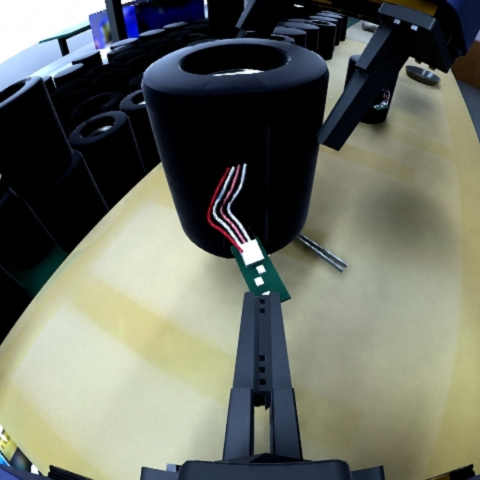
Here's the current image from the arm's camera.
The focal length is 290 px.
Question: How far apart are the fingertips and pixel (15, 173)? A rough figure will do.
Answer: Around 28 cm.

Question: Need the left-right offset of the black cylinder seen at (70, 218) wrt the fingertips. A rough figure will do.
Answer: Left: 21 cm.

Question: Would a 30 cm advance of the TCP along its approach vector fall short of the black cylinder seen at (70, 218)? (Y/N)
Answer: N.

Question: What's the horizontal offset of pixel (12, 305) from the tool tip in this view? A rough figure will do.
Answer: Left: 28 cm.

